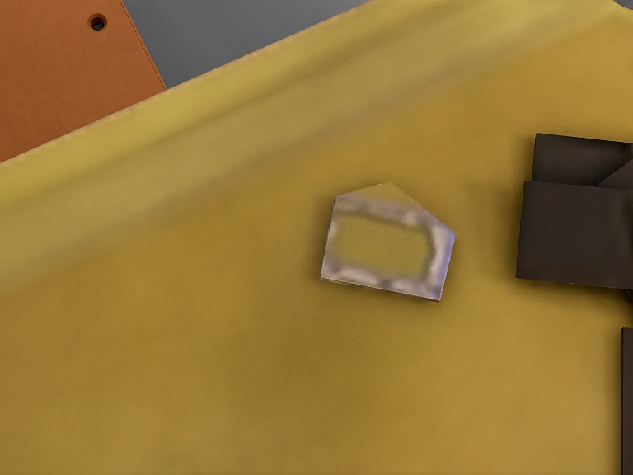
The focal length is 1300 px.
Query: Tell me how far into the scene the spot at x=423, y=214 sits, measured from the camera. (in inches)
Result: 12.0 inches
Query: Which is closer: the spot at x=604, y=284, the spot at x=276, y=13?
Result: the spot at x=604, y=284
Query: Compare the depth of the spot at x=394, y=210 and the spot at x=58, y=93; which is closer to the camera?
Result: the spot at x=394, y=210
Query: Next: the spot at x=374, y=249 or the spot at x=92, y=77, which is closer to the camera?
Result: the spot at x=374, y=249
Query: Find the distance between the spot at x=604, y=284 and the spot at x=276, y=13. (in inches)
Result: 35.5 inches
